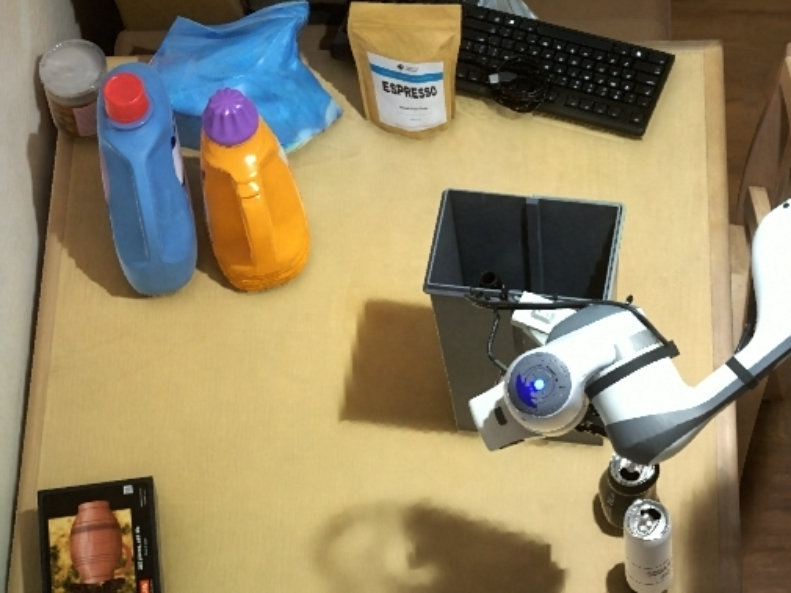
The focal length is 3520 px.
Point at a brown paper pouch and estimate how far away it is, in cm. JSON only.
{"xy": [406, 86], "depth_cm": 461.5}
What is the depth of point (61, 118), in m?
4.690
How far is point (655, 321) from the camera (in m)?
4.494
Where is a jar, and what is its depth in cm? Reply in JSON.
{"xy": [74, 111], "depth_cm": 466.7}
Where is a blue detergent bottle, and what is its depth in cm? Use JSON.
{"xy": [126, 147], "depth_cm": 440.6}
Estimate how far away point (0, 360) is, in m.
4.392
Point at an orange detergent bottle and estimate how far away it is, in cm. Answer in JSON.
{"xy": [238, 191], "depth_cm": 440.9}
